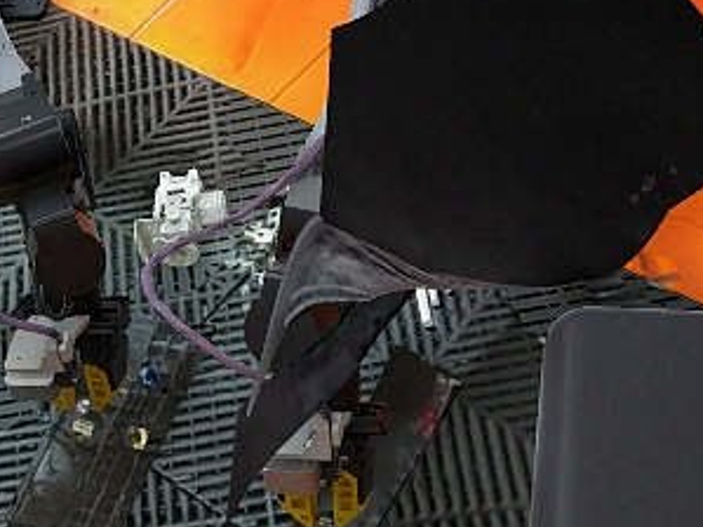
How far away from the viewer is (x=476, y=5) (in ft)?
3.11

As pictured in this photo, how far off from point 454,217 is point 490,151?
1.91 inches

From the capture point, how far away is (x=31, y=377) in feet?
3.88

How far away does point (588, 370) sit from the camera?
0.79 meters

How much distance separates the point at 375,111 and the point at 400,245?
0.09 metres

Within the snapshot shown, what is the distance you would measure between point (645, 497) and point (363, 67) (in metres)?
0.33

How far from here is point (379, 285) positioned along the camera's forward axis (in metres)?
0.95

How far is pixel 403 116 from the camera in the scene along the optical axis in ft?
3.01

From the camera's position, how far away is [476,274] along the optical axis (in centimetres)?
92.9

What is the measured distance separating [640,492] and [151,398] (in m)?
0.65

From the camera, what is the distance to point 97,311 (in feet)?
4.09

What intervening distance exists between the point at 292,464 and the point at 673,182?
0.34 meters

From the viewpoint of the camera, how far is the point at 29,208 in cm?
114.9

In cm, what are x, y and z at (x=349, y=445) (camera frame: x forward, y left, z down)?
(111.7, 0.2, 14.0)

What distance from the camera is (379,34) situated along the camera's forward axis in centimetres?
91.6

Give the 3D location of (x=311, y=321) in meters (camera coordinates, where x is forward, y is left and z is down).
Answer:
(1.040, 0.029, 0.041)

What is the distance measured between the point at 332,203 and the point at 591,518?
276 millimetres

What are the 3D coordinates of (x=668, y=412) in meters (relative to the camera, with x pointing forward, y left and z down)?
(0.764, -0.166, 0.078)
